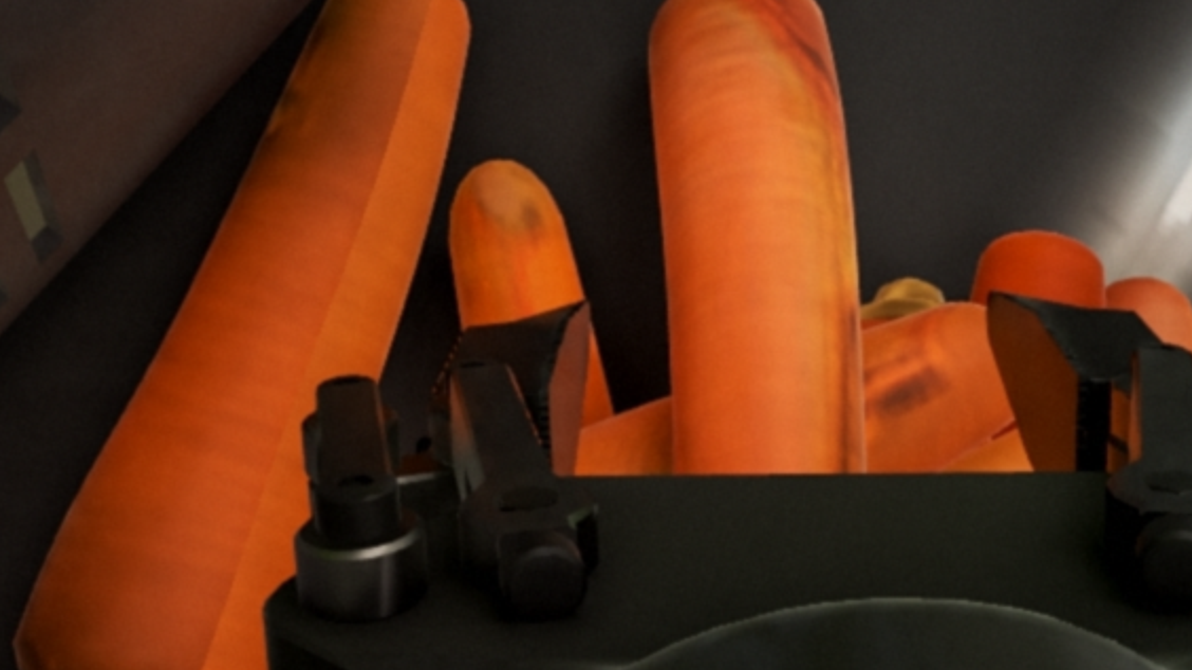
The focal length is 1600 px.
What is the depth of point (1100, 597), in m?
0.12
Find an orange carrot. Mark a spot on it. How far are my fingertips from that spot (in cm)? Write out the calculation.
Where the fingertips would meet: pixel (787, 315), depth ≈ 23.9 cm
Orange carrot: pixel (774, 64), depth ≈ 29.0 cm
Forward = object depth - fingertip depth = 29.0 - 23.9 = 5.1 cm
Right of the fingertips ≈ 0.0 cm
Down from the fingertips ≈ -4.3 cm
Distance = √(forward² + right² + down²) = √(5.1² + 0.0² + (-4.3)²) = 6.7 cm
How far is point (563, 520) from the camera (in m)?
0.12
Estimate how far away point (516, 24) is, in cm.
33.6
